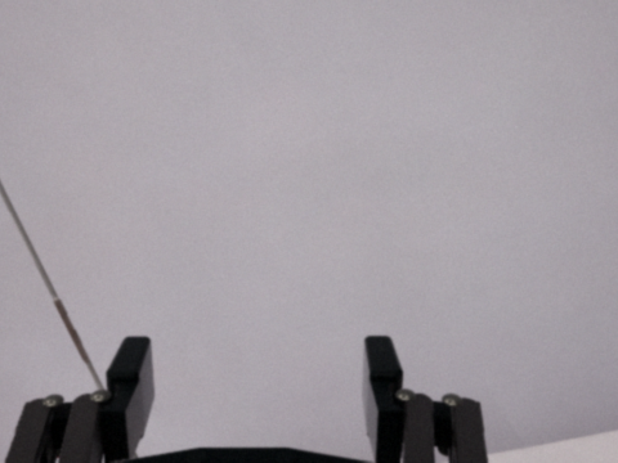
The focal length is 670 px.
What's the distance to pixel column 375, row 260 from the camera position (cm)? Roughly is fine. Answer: Roughly 35cm from the viewpoint.
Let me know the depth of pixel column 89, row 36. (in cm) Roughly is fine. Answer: Pixel column 89, row 36 sits about 34cm away.
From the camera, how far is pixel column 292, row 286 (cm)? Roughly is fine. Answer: Roughly 36cm.
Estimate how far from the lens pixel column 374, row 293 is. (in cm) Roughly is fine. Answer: Around 36cm.
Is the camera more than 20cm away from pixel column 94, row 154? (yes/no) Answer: Yes.
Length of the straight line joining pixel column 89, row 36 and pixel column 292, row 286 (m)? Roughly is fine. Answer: They're about 0.17m apart.
